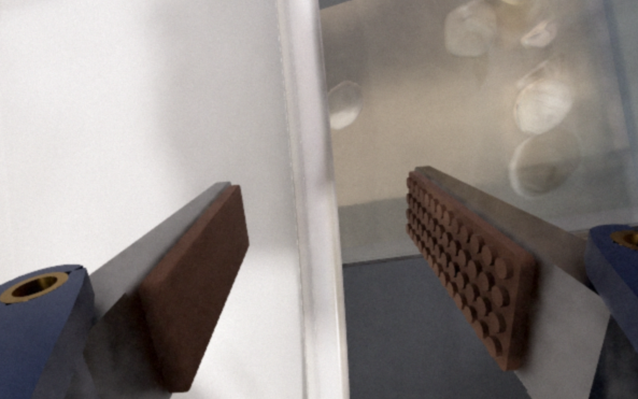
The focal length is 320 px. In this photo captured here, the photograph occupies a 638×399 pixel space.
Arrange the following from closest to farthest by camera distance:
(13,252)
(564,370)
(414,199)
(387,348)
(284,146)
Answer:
(564,370)
(414,199)
(284,146)
(387,348)
(13,252)

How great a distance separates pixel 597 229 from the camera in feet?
0.126

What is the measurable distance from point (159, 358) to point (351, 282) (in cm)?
16.6

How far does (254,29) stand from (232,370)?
0.200 m

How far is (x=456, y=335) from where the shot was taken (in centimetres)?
19.2

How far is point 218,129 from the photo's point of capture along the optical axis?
0.619 feet

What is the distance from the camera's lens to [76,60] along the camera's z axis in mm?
209

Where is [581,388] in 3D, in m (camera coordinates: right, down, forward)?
(0.030, 0.022, 0.037)

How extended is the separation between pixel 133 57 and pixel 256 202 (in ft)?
0.399

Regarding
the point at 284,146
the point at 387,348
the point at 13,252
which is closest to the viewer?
the point at 284,146

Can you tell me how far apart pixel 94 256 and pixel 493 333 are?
0.239 meters

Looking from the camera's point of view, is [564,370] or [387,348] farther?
[387,348]

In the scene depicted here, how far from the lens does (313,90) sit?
0.126 meters

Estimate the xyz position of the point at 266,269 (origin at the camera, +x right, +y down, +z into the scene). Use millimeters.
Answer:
(-31, 41, 185)

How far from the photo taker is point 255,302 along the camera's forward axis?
18.7cm

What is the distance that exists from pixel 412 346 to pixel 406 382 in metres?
0.023

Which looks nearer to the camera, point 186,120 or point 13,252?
point 186,120

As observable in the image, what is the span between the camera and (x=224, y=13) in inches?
7.30

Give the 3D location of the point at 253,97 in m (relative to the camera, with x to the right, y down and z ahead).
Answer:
(-0.038, -0.058, 0.184)

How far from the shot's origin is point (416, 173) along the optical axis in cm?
9.0

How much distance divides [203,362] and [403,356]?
0.124m

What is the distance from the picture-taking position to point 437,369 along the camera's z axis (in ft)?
0.640

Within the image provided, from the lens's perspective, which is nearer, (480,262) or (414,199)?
(480,262)
